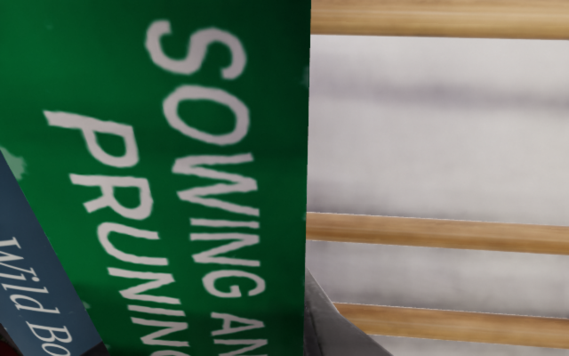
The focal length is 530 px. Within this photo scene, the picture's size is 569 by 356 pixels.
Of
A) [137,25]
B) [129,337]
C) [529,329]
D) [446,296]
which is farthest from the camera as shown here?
[446,296]

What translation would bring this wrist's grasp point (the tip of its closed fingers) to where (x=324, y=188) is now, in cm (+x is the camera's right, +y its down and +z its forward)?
(3.2, -1.5, 17.8)

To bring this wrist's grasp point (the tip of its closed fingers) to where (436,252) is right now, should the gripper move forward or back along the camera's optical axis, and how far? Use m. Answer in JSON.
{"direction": "forward", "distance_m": 0.169}

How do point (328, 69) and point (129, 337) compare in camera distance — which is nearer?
point (129, 337)

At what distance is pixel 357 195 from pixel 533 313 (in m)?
0.119

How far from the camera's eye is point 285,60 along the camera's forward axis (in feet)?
0.099

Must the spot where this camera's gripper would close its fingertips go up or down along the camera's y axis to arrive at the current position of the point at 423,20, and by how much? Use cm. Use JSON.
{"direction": "up", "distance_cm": 7.7}

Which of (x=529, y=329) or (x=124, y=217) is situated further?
(x=529, y=329)

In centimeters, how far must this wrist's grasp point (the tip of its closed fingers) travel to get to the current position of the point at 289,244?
9.9

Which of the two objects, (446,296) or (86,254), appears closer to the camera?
(86,254)

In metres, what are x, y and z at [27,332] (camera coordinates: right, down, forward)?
(-0.050, 0.030, 0.103)

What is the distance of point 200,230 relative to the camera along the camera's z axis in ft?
0.131

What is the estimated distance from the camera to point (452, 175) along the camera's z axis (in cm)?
31.1

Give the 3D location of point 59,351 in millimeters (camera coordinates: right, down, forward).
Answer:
(-45, 35, 107)

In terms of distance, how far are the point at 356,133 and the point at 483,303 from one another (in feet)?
0.400

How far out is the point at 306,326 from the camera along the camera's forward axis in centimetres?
9.8

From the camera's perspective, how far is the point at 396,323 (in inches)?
10.38

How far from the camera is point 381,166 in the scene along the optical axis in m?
0.316

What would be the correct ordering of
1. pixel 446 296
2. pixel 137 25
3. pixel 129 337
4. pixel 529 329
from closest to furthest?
pixel 137 25
pixel 129 337
pixel 529 329
pixel 446 296

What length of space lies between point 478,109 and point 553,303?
0.388 feet

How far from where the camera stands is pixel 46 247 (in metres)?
0.086

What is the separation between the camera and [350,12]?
19.0 cm

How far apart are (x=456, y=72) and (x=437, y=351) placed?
0.534ft

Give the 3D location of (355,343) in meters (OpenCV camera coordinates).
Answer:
(0.012, 0.028, 0.089)

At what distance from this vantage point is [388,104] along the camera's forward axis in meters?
0.318

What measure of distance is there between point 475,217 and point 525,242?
0.048 m
